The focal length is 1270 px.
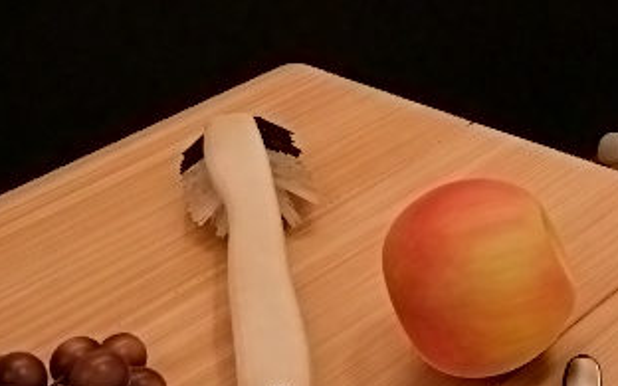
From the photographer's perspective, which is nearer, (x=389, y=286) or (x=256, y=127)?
(x=389, y=286)

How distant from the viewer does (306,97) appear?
0.72 meters

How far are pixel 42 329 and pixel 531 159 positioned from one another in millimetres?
247

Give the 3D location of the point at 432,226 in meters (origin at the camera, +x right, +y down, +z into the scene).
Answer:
(0.044, 0.012, 0.450)

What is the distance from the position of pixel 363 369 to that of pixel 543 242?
94 millimetres

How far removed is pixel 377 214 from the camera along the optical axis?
597 mm

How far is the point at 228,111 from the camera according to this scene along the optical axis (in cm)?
71.5

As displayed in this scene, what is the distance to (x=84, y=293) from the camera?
56.8 centimetres

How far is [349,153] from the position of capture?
2.146 feet

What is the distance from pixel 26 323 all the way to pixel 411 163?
202 mm

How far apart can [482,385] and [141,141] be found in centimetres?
28.6

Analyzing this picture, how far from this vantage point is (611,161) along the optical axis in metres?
1.50

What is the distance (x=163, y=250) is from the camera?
23.32 inches

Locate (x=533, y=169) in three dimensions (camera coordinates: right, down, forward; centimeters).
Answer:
(11.1, -1.2, 61.6)

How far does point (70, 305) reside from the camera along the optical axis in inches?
22.09
